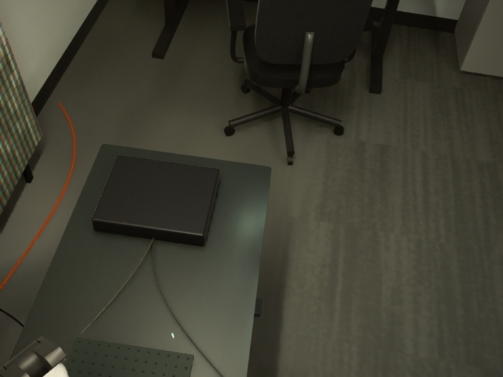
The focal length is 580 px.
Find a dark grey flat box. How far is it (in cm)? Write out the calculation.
Pixel: (164, 207)
Endpoints: (102, 191), (212, 207)
Span in the image = √((212 − 102)² + (207 − 191)²) = 111 px
True span ≈ 33.5 cm
Depth = focal length × true span ÷ span in the image = 580 × 33.5 ÷ 111 = 175.0 cm
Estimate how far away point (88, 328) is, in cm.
151.6
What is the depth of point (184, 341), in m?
1.506
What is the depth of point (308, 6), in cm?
233.8
